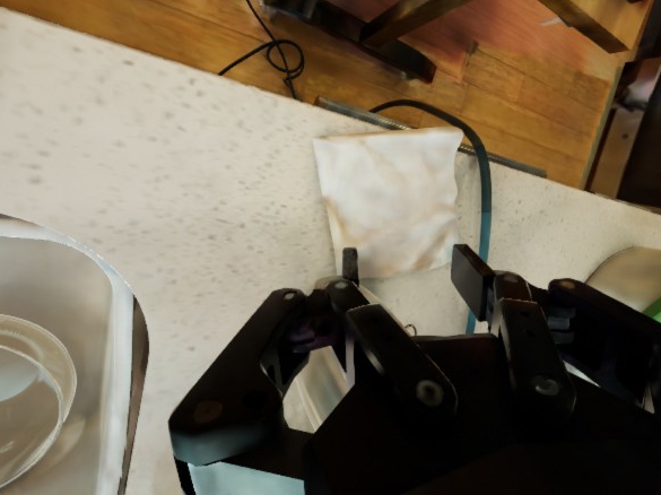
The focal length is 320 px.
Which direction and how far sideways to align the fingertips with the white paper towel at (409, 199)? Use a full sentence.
The off-center distance of the white paper towel at (409, 199) from the gripper centerline is 2.2 centimetres right.
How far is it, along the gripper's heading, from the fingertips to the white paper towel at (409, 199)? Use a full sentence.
Looking down the gripper's axis, the fingertips are behind the white paper towel at (409, 199) by 9.5 centimetres.
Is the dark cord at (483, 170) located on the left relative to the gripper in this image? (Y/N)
N
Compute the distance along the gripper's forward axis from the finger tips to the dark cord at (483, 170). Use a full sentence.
For the fingertips to be even with the dark cord at (483, 170), the arm must advance 11.2 centimetres.
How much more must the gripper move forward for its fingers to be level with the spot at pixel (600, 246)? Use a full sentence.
To be level with the spot at pixel (600, 246), the gripper must still advance 20.1 centimetres.
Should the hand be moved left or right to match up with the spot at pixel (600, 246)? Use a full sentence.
In this image, the spot at pixel (600, 246) sits on the gripper's right.
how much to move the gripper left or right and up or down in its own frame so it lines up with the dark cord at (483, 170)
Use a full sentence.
To center the dark cord at (483, 170) on the tool axis, the gripper moves 8.8 centimetres right and 2.9 centimetres up.
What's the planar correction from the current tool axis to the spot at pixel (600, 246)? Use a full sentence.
The in-plane displacement from the gripper axis to the spot at pixel (600, 246) amounts to 28.7 centimetres right and 8.3 centimetres down.
